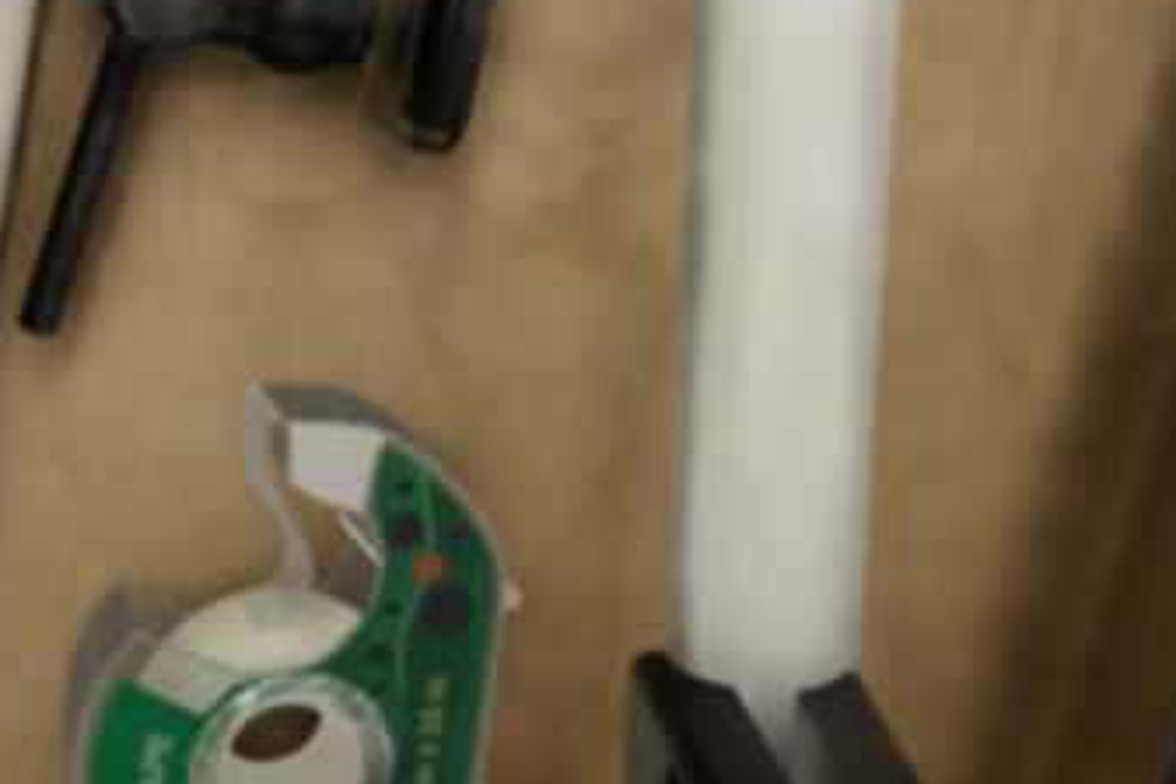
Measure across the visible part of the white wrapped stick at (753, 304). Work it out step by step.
Real size ≈ 1.7 cm
Edge pixels: (679, 302), (881, 309)
Size in pixels = √((881 - 679)² + (309 - 302)²) = 202 px
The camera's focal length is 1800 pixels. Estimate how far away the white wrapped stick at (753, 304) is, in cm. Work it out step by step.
Distance from the camera = focal length × real size / size in pixels = 1800 × 1.7 / 202 = 15.1 cm
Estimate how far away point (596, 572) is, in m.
0.34
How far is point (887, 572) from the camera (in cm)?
35.4
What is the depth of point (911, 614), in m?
0.36
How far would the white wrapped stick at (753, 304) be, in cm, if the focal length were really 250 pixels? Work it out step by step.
Distance from the camera = focal length × real size / size in pixels = 250 × 1.7 / 202 = 2.1 cm
